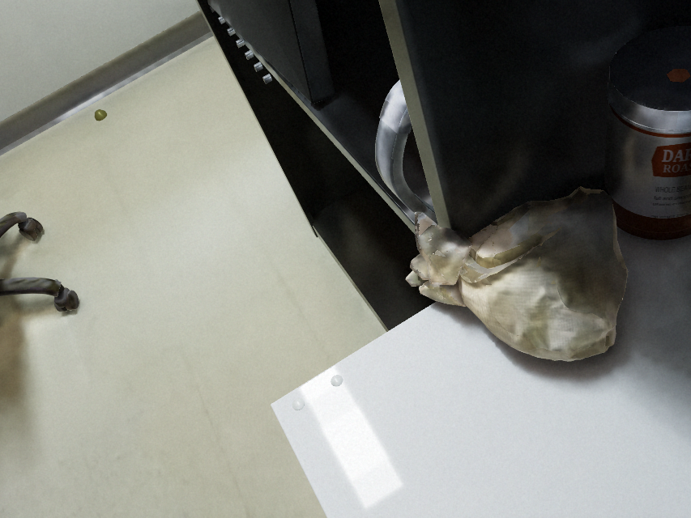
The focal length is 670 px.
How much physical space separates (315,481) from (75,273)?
1.635 meters

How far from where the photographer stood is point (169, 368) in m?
1.657

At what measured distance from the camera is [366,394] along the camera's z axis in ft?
1.768

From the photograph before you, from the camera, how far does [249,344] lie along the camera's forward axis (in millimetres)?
1636

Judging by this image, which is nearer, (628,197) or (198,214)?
(628,197)

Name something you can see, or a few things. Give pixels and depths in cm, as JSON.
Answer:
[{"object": "crumpled brown bag", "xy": [513, 286], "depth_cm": 49.8}]

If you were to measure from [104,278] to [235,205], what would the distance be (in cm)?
42.5

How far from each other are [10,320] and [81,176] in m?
0.552

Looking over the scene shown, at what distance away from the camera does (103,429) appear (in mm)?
1604

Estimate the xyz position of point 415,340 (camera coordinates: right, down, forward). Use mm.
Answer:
(57, 67, 556)

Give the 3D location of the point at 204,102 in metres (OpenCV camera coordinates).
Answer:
(-0.479, -0.532, 2.275)

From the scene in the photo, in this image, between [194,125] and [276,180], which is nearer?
[276,180]

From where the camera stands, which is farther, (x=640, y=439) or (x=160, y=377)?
(x=160, y=377)

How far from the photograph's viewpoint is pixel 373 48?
1004 millimetres

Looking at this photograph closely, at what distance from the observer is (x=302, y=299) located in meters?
1.672

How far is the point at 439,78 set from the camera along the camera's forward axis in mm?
435

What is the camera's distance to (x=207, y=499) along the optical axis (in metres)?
1.427

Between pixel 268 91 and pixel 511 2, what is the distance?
3.549 feet
